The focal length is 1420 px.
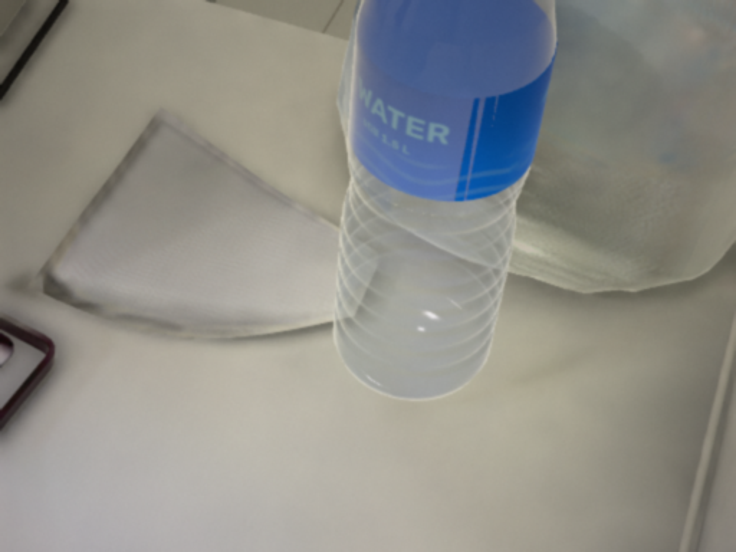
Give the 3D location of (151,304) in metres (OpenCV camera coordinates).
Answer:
(-0.121, 0.016, 0.791)

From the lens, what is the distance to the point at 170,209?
0.84 meters

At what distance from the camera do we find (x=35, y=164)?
860 millimetres

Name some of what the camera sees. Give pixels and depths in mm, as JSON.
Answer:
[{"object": "grey sheet", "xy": [181, 213], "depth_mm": 838}, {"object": "clear water bottle", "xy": [423, 324], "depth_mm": 703}]

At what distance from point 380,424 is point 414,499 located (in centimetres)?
4.9

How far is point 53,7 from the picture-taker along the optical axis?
96.1 cm

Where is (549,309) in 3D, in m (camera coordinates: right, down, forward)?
(0.104, 0.019, 0.811)

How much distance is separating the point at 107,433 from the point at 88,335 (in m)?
0.07

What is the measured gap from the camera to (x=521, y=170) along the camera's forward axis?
647 mm

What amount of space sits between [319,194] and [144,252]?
0.12 meters

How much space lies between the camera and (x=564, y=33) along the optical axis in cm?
68.6

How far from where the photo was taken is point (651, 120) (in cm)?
69.0

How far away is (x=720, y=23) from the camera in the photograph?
26.12 inches

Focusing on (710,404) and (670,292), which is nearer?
(710,404)

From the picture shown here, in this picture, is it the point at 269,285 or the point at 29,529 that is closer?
the point at 29,529

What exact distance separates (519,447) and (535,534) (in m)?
0.05

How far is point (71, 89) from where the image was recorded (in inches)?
35.72

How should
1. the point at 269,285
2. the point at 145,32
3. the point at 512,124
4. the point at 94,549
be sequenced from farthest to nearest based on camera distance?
the point at 145,32
the point at 269,285
the point at 94,549
the point at 512,124
